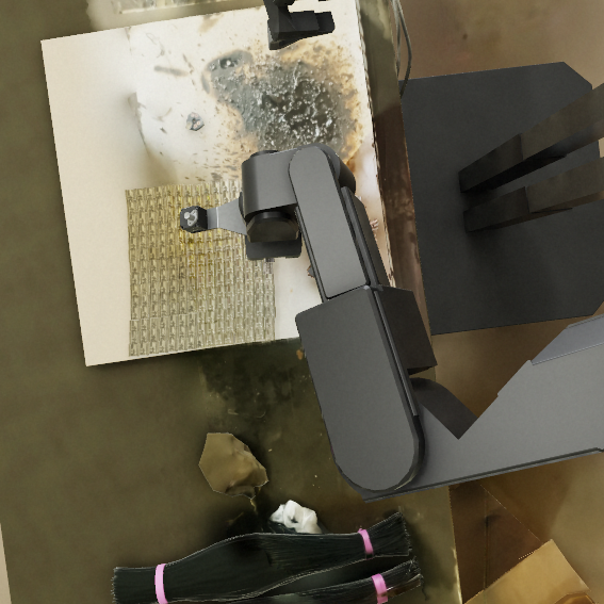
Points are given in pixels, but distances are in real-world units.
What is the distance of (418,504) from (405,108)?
3.046ft

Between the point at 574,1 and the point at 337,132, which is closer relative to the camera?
the point at 337,132

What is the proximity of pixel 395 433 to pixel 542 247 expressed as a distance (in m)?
1.098

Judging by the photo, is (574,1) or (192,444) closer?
(192,444)

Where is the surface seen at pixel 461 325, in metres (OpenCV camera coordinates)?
(0.377, 0.055, 1.432)

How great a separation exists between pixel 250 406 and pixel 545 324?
1.125 meters

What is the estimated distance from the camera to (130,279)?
0.808 meters

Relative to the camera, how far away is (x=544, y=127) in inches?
38.70

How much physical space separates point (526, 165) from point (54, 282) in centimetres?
85.0

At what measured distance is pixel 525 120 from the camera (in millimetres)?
1430

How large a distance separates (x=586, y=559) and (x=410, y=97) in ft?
4.407

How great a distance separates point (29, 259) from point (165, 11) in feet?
1.293

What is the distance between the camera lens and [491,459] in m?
0.465

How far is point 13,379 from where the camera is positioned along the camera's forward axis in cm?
83.1

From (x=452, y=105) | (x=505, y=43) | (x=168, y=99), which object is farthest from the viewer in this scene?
(x=505, y=43)

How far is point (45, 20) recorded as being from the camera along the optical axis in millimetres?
823

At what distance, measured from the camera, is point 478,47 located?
1660 mm

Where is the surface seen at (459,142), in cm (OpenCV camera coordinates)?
(37.1, -37.6, 142.3)

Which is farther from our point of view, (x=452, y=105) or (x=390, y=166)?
(x=452, y=105)

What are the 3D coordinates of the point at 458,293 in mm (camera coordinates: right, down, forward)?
(369, -20, 1431)

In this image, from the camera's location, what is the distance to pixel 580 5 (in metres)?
1.672

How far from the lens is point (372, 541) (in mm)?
820

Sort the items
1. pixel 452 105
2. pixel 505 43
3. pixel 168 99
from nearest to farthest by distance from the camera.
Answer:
pixel 168 99 < pixel 452 105 < pixel 505 43
